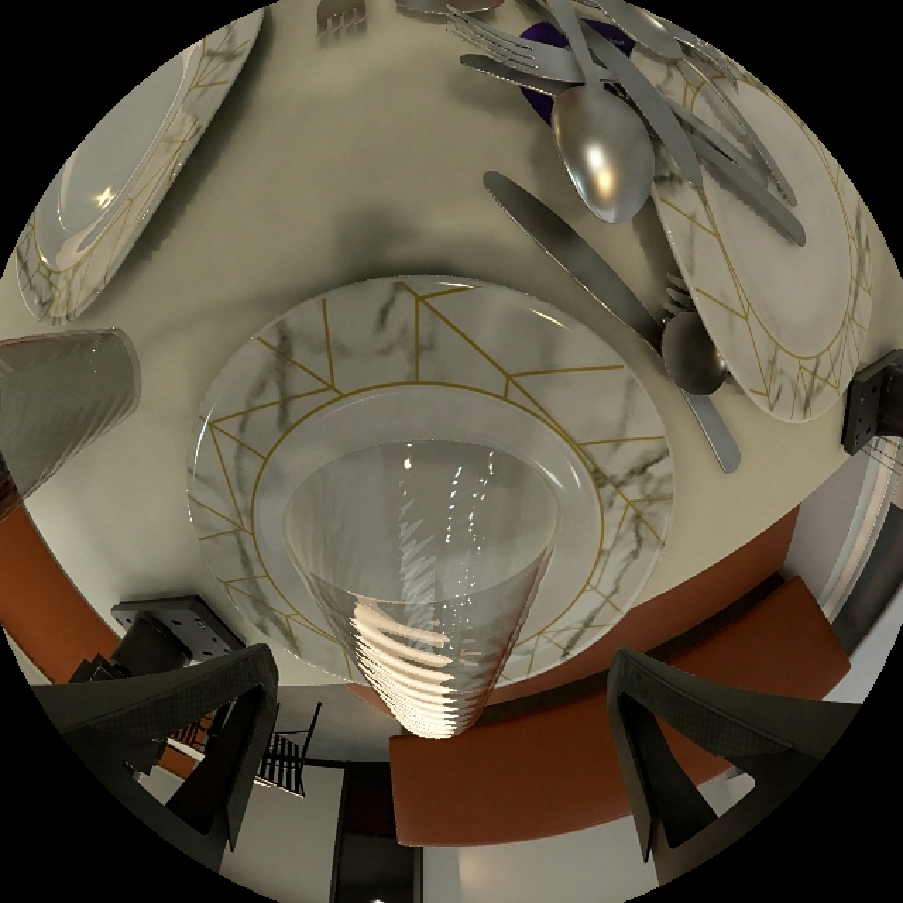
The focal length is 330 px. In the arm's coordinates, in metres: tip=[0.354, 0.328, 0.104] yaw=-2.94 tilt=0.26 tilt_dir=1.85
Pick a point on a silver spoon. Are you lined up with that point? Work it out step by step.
Silver spoon: at (591, 136)
Going straight down, the gripper lands at: (437, 665)
Offset right in the picture ≈ 0.049 m
Offset up in the picture ≈ 0.149 m
Picture right, in the arm's axes = (cos(yaw), sin(yaw)) = (cos(-2.94), sin(-2.94)) = (-0.980, -0.200)
Picture up, in the arm's axes = (-sin(yaw), cos(yaw)) = (0.200, -0.980)
Move = offset right × picture right + offset up × picture up = 0.049 × (-0.980, -0.200) + 0.149 × (0.200, -0.980) = (-0.018, -0.156) m
Goal = tip + move = (0.354, 0.328) + (-0.018, -0.156) = (0.336, 0.172) m
Distance to move = √((-0.018)² + (-0.156)²) = 0.157 m
Lined up (within 0.02 m)? 0.157 ≥ 0.02, so no
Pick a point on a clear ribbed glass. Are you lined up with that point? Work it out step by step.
Clear ribbed glass: at (359, 535)
Going straight down, the gripper lands at: (437, 665)
Offset right in the picture ≈ -0.033 m
Offset up in the picture ≈ -0.001 m
Picture right, in the arm's axes = (cos(yaw), sin(yaw)) = (cos(-2.94), sin(-2.94)) = (-0.980, -0.200)
Picture up, in the arm's axes = (-sin(yaw), cos(yaw)) = (0.200, -0.980)
Move = offset right × picture right + offset up × picture up = -0.033 × (-0.980, -0.200) + (-0.001) × (0.200, -0.980) = (0.032, 0.008) m
Goal = tip + move = (0.354, 0.328) + (0.032, 0.008) = (0.386, 0.336) m
Distance to move = √(0.032² + 0.008²) = 0.033 m
Lined up (within 0.02 m)? 0.033 ≥ 0.02, so no
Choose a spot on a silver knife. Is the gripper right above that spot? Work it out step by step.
Silver knife: at (519, 202)
Going straight down, the gripper lands at: (437, 665)
Offset right in the picture ≈ 0.032 m
Offset up in the picture ≈ 0.132 m
Picture right, in the arm's axes = (cos(yaw), sin(yaw)) = (cos(-2.94), sin(-2.94)) = (-0.980, -0.200)
Picture up, in the arm's axes = (-sin(yaw), cos(yaw)) = (0.200, -0.980)
Move = offset right × picture right + offset up × picture up = 0.032 × (-0.980, -0.200) + 0.132 × (0.200, -0.980) = (-0.005, -0.136) m
Goal = tip + move = (0.354, 0.328) + (-0.005, -0.136) = (0.349, 0.192) m
Distance to move = √((-0.005)² + (-0.136)²) = 0.136 m
Lined up (within 0.02 m)? 0.136 ≥ 0.02, so no
